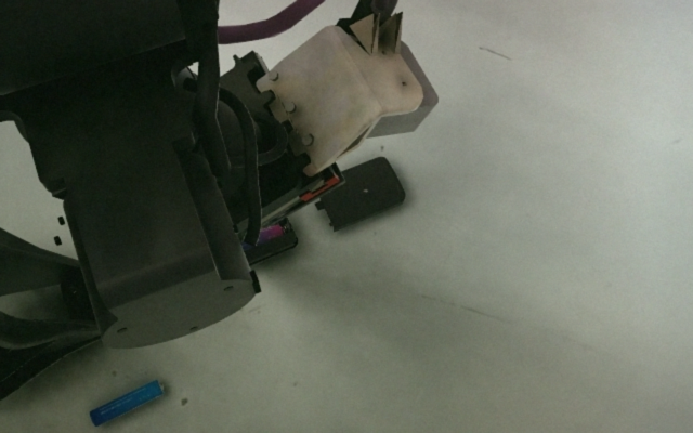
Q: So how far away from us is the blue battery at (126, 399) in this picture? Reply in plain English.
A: Maybe 438 mm.
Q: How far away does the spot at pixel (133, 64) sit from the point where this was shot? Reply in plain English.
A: About 248 mm.
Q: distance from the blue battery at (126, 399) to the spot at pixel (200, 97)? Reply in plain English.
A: My estimate is 252 mm.
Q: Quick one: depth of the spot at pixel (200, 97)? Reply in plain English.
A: About 252 mm from the camera.
